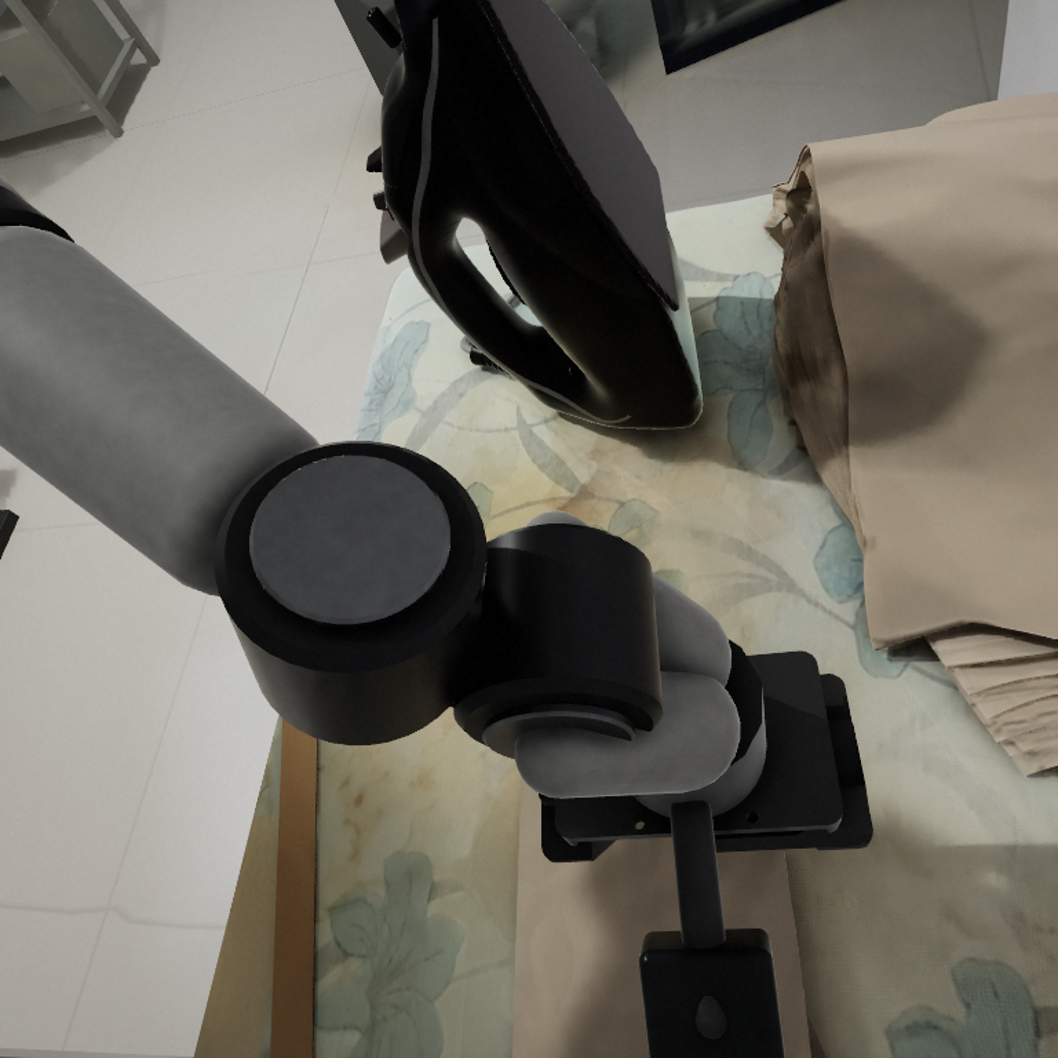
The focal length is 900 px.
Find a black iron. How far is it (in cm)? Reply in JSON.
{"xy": [520, 137], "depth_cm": 40.7}
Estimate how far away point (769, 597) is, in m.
0.507
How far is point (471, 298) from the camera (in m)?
0.540
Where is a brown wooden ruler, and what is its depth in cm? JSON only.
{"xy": [289, 971], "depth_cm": 48.3}
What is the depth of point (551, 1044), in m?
0.425
